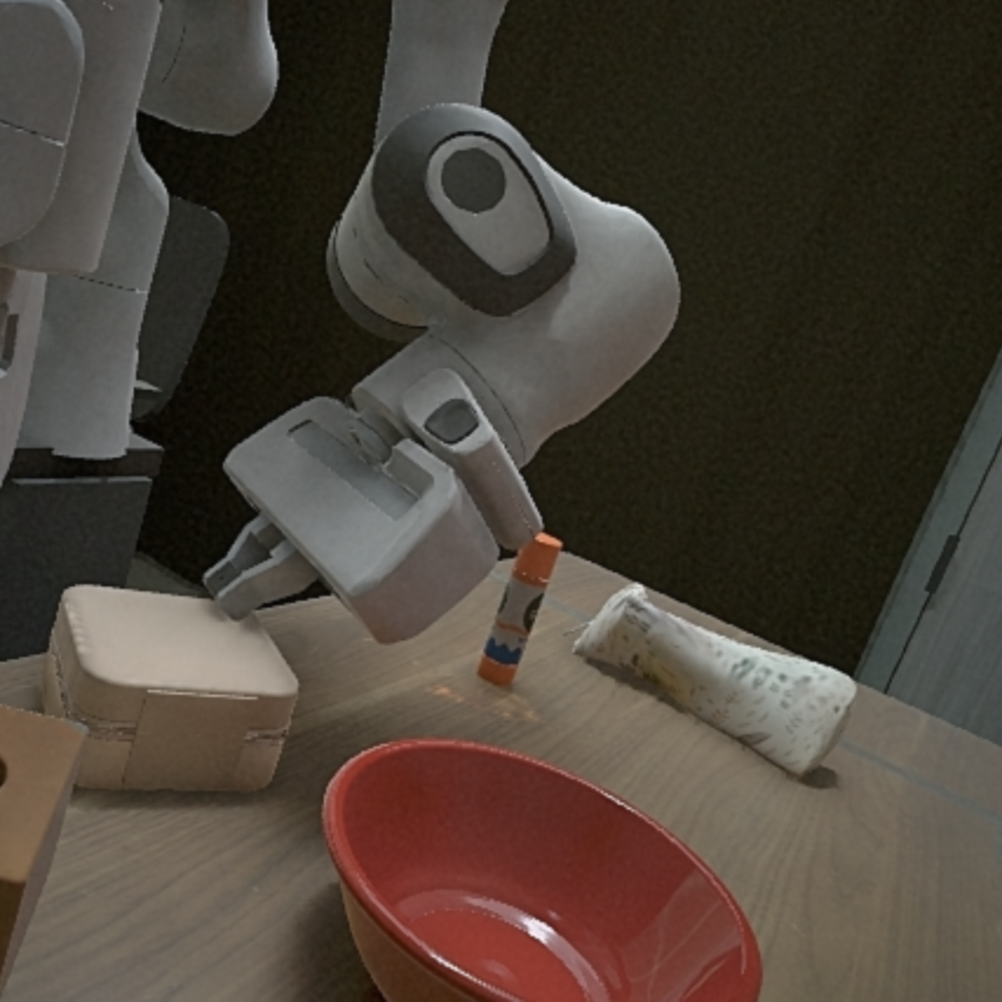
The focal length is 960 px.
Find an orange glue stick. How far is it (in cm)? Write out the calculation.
Position in the image: (505, 630)
Endpoints: (492, 682), (530, 576)
Span in pixels = sqrt((530 - 492)^2 + (682 - 576)^2) = 113 px
Actual span ≈ 7.7 cm
Distance = focal length * actual span / span in pixels = 960 * 7.7 / 113 = 65.4 cm
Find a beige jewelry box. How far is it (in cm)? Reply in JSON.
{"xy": [198, 700], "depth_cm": 40.0}
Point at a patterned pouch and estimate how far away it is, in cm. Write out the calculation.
Position in the image: (648, 639)
Endpoints: (598, 614), (842, 736)
Span in pixels = sqrt((842 - 598)^2 + (736 - 614)^2) = 273 px
Actual span ≈ 18.7 cm
Distance = focal length * actual span / span in pixels = 960 * 18.7 / 273 = 65.8 cm
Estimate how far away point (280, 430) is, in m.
0.55
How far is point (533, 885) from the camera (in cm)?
40.7
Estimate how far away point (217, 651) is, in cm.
43.6
